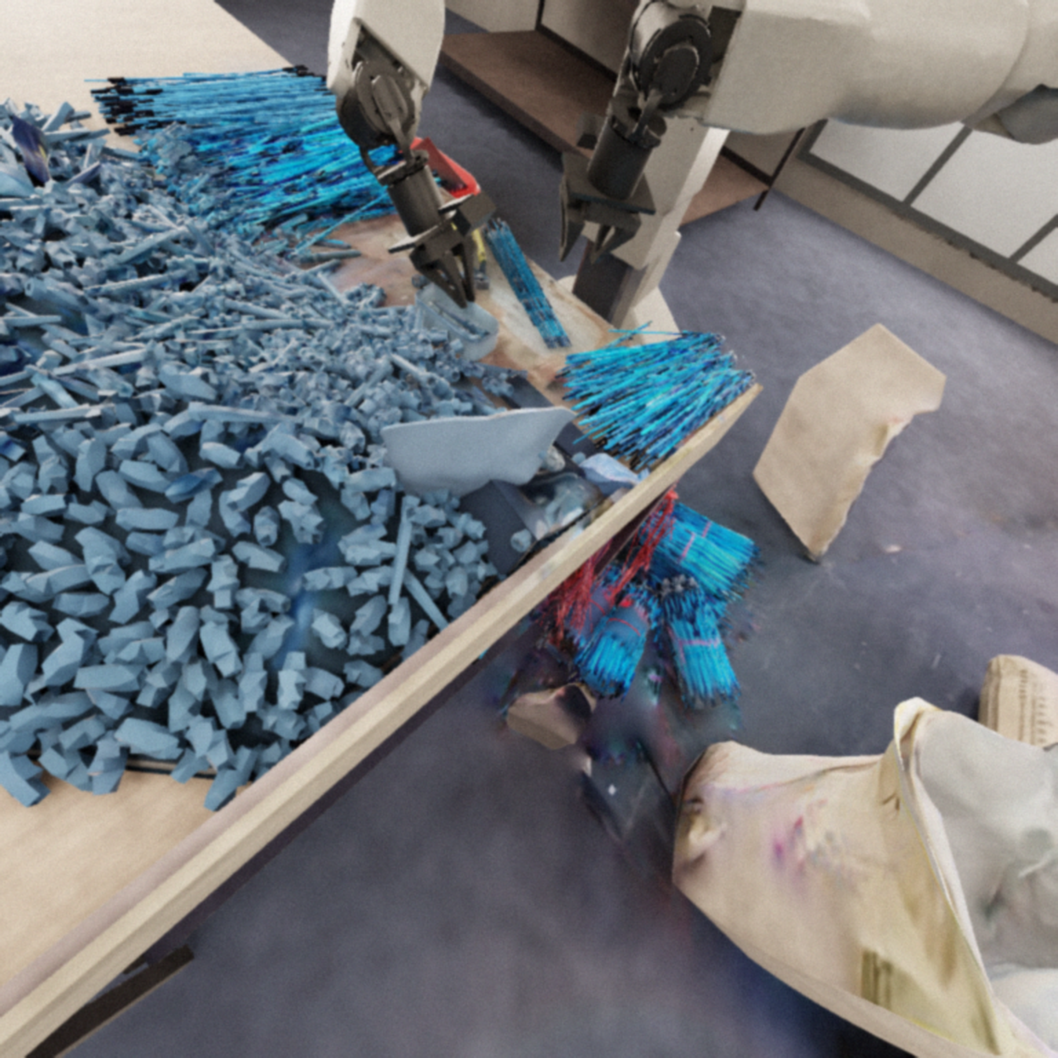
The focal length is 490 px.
Query: How long is the pale blue-grey curved sheet near <480, 456> physically in mm? Number only.
Result: 150
Query: Checking: how far is the pale blue-grey curved sheet near <480, 456> from my camera right now in mm? Number only.
Result: 439
